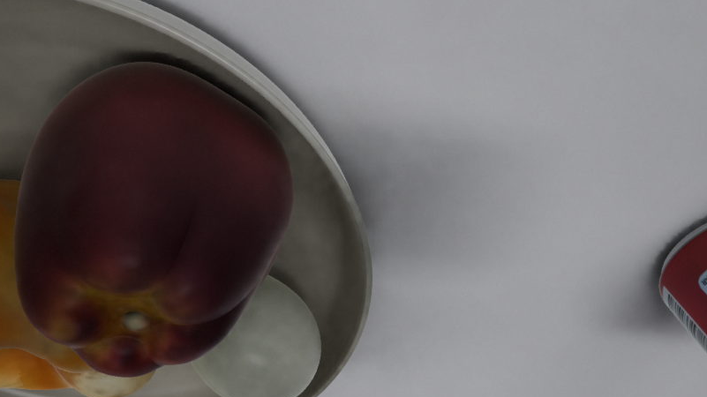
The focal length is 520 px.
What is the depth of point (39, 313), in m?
0.108
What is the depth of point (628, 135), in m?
0.190
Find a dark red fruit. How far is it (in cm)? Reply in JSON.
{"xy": [98, 229], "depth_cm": 10.0}
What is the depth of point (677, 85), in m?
0.179
